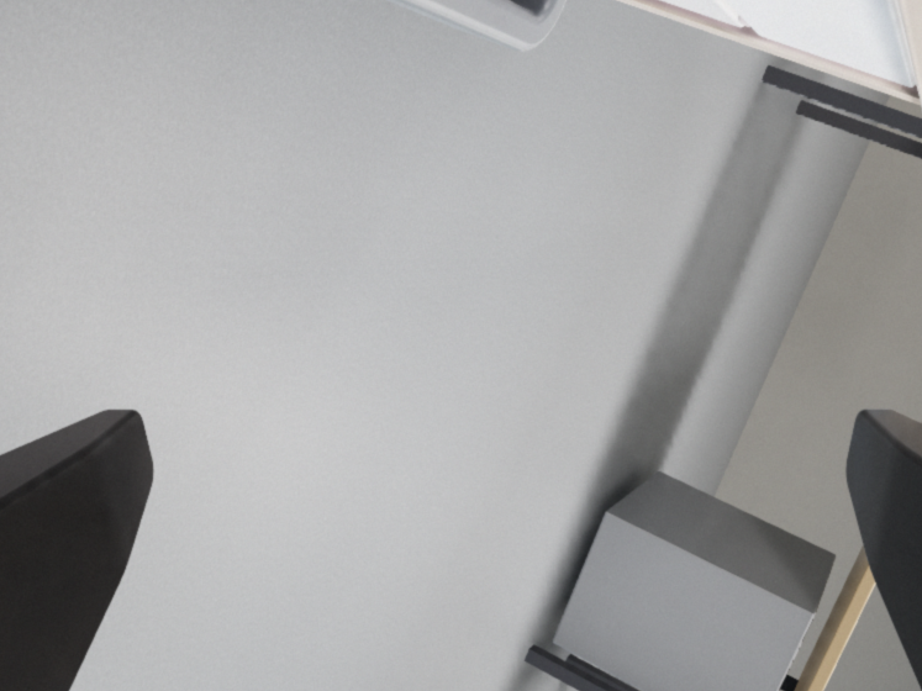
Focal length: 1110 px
Does the point at (788,15) lie on the left-hand or right-hand side of the gripper? -> Right
Find the left/right offset of the point at (438,15) relative to the tips of the gripper. [cm] -> Left: 1.2 cm
How far must the end effector move forward until its tips are level with the point at (812,31), in cm? -> 15.9 cm
Along the gripper's forward direction, how far do the fingertips have left to the point at (438,15), in cm? -> 9.0 cm
Depth estimate for the point at (788,15), please. [cm] -> 25.6 cm
What left-right shift would put the TCP in line with the point at (812,31), in cm? -> Right: 7.2 cm
